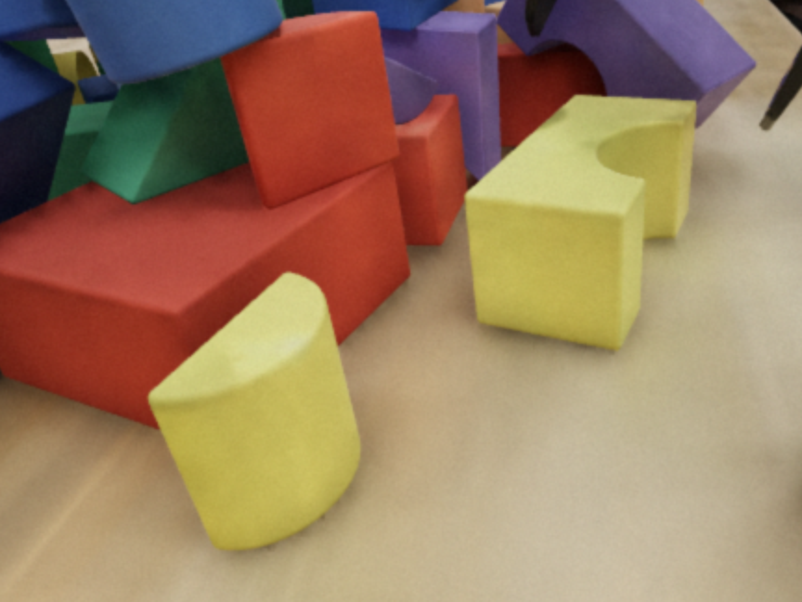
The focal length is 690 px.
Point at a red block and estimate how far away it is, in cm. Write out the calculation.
Position in the image: (309, 142)
Endpoints: (293, 18), (339, 181)
Size in pixels = √((339 - 293)² + (181 - 18)²) = 169 px
Physical size ≈ 3.7 cm
Depth = focal length · physical size / size in pixels = 690 · 3.7 / 169 = 15.1 cm
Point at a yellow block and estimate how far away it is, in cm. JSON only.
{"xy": [630, 164], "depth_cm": 18.7}
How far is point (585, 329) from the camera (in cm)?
15.8
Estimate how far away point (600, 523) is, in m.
0.12
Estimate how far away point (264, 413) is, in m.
0.11
